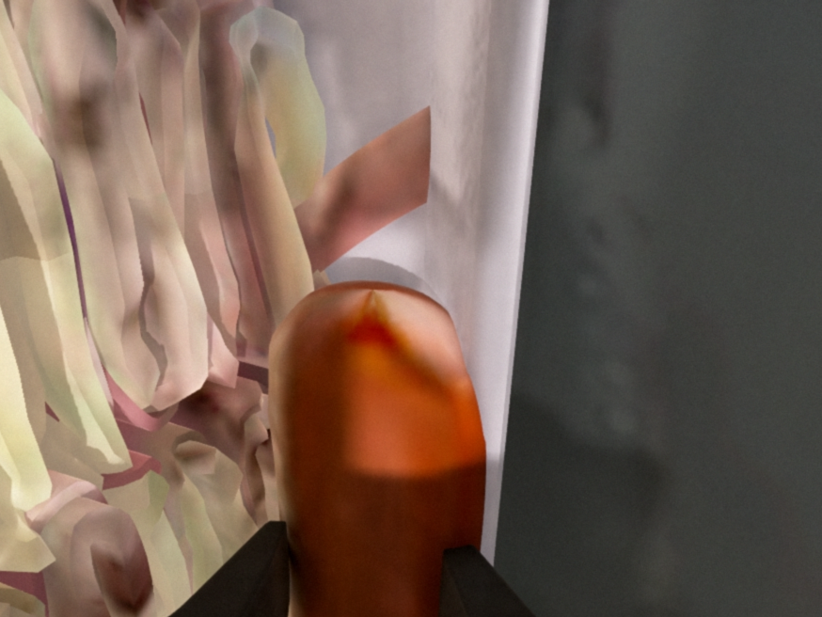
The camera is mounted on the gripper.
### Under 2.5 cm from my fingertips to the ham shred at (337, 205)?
no

